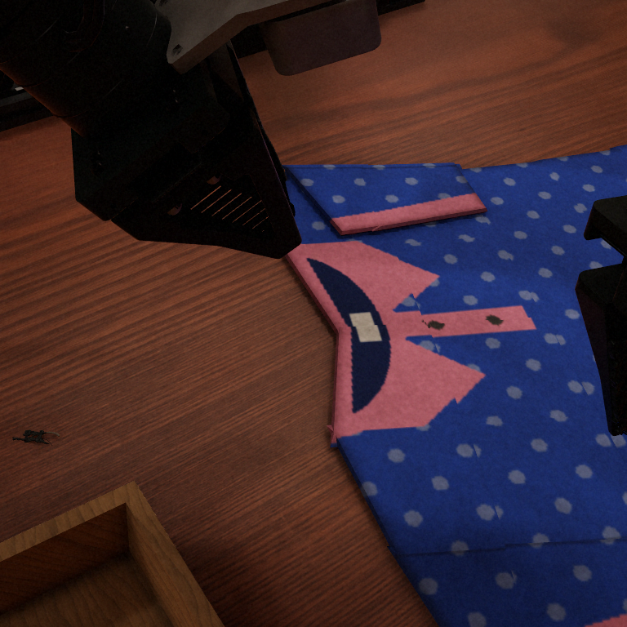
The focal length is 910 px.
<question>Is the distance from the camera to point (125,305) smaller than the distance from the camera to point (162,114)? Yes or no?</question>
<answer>no</answer>
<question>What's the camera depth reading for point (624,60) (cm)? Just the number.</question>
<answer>77.2</answer>
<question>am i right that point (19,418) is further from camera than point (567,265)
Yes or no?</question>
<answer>no</answer>
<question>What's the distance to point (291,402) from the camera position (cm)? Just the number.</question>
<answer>47.5</answer>
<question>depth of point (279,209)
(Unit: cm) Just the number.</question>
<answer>38.5</answer>
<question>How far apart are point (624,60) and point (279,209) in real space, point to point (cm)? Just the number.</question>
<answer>50.6</answer>
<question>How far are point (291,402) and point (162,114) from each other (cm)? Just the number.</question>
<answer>19.3</answer>
